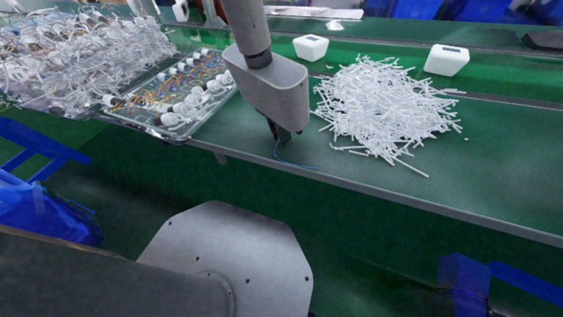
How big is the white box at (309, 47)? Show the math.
True span ≈ 12.5 cm
Endpoints: (293, 42), (325, 52)
Span in pixels = √((325 - 293)² + (52 - 42)²) = 34 px
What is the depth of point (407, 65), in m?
0.60
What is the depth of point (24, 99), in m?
0.50
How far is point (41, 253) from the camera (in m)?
0.15
